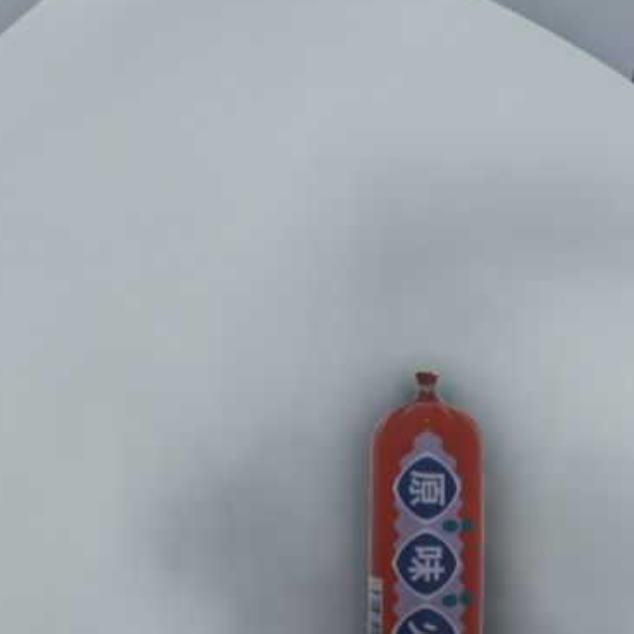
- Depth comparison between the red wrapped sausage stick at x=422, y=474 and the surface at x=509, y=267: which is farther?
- The surface at x=509, y=267.
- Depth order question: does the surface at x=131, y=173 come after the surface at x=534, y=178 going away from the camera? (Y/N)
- Y.
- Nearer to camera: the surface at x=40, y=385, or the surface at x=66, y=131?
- The surface at x=40, y=385.
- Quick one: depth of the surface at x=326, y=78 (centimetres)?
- 19.7 centimeters.
